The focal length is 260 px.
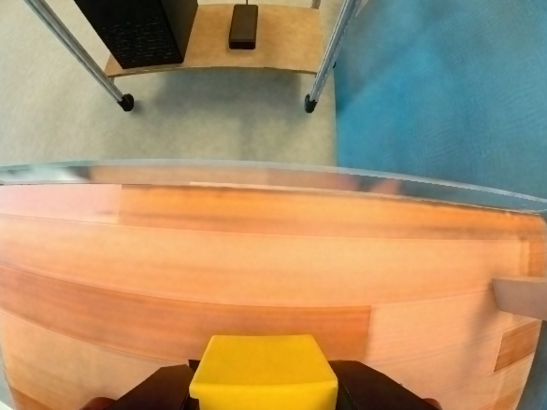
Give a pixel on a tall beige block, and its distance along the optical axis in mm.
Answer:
[519,297], 91 mm

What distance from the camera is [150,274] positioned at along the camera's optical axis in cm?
10.0

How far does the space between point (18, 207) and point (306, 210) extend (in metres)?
0.158

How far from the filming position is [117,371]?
0.300 ft

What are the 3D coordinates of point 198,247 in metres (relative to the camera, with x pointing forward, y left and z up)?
(0.104, 0.031, -0.017)

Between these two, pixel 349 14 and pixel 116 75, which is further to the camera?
pixel 116 75

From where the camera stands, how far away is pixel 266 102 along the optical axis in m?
0.692

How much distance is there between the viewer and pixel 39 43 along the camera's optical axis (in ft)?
2.234

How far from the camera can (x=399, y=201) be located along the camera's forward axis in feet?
0.371

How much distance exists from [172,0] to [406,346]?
58.7cm

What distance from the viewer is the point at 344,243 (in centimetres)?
10.8

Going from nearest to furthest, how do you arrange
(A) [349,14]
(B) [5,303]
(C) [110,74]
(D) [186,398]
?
(D) [186,398] → (B) [5,303] → (A) [349,14] → (C) [110,74]

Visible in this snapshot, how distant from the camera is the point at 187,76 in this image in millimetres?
689

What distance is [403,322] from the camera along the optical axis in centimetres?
10.5

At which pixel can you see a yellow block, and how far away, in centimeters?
[280,402], 3.9 centimeters

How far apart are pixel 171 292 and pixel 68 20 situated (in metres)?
1.379

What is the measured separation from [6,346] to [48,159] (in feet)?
2.684

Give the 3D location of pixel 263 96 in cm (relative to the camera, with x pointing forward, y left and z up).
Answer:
(69.4, 2.6, 30.6)
